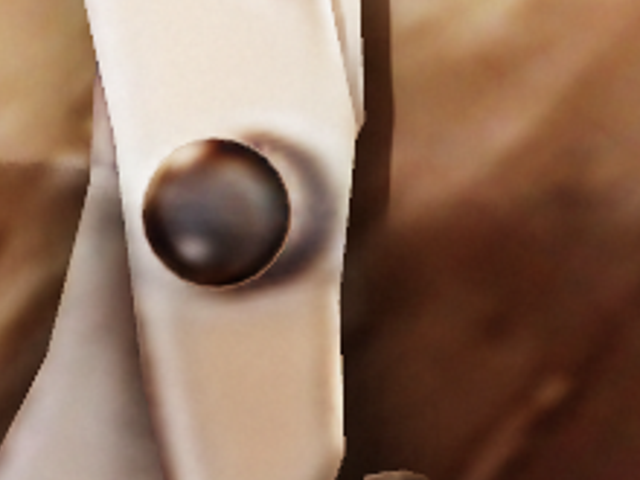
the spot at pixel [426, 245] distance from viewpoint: 0.120 m
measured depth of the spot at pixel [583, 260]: 0.120 m
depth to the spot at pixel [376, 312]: 0.120 m
